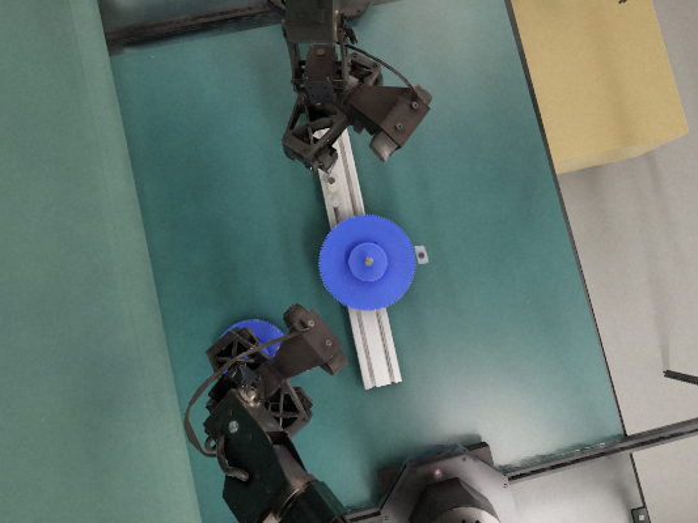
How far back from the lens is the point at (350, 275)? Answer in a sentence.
It's roughly 26.8 inches from the lens.
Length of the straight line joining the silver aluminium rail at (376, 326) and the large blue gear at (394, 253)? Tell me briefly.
approx 4.8 inches
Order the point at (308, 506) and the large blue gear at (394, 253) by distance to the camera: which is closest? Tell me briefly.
the point at (308, 506)
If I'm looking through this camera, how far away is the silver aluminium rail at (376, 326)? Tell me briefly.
About 27.5 inches from the camera.
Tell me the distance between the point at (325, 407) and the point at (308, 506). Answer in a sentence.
The distance is about 14.1 inches.
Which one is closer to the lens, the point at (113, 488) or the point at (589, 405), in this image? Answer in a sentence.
That would be the point at (113, 488).
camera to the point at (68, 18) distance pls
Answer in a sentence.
Its depth is about 26.1 inches.
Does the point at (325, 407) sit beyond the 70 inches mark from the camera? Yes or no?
no
